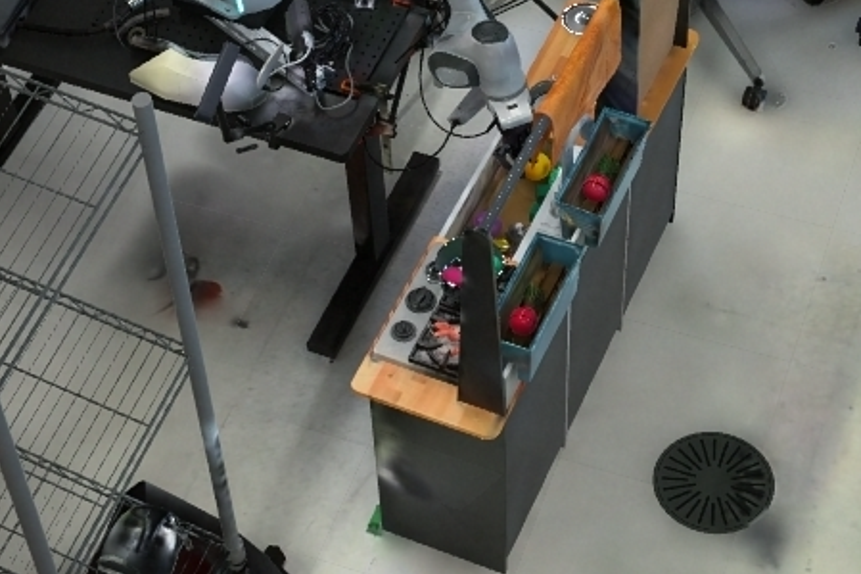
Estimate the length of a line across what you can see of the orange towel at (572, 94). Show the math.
Physical size ≈ 33.6 cm
Endpoints: (531, 165), (621, 13)
Size in pixels = √((621 − 531)² + (165 − 13)²) = 177 px
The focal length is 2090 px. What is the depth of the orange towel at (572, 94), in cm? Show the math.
Depth = focal length × physical size ÷ size in pixels = 2090 × 33.6 ÷ 177 = 396.7 cm
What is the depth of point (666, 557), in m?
4.285
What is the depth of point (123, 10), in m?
4.285
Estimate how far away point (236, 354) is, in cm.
467.6
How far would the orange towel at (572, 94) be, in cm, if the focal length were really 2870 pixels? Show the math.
Depth = focal length × physical size ÷ size in pixels = 2870 × 33.6 ÷ 177 = 544.8 cm
